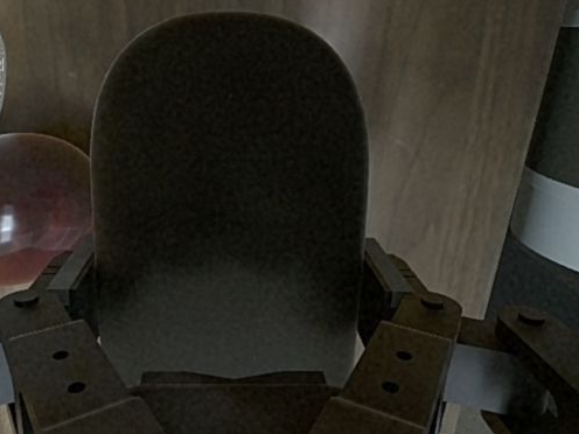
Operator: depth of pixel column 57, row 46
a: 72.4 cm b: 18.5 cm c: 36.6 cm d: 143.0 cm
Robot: b
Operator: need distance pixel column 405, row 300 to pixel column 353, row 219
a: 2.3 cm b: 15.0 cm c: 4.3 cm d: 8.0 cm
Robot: a
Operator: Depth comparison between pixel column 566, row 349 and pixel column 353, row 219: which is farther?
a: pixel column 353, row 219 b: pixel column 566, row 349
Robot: a
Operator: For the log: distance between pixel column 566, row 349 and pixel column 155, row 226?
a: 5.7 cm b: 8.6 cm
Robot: b
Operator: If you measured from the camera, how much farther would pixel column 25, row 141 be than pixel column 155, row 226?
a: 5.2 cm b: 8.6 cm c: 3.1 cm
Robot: a
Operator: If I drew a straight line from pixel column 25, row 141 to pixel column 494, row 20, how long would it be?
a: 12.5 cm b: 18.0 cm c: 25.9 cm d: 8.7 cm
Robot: b
